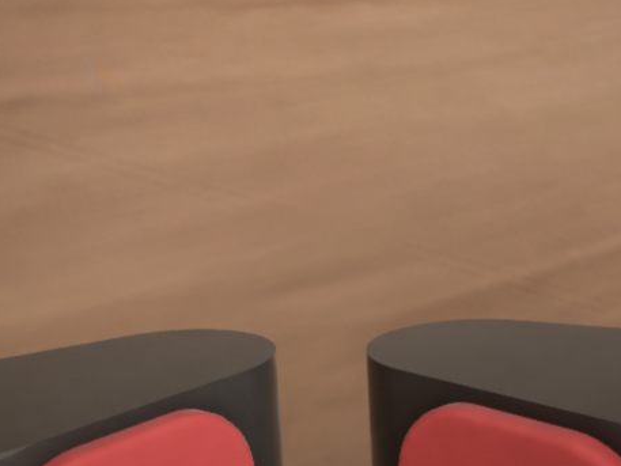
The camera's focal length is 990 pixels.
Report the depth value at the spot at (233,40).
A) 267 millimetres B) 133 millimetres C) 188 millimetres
A) 267 millimetres
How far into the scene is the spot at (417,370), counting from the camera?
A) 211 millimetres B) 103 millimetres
B) 103 millimetres
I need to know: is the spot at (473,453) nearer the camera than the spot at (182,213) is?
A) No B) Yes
B) Yes
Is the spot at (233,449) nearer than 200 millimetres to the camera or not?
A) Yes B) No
A) Yes
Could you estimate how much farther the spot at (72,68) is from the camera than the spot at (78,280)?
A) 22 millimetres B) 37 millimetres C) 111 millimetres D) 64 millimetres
B) 37 millimetres
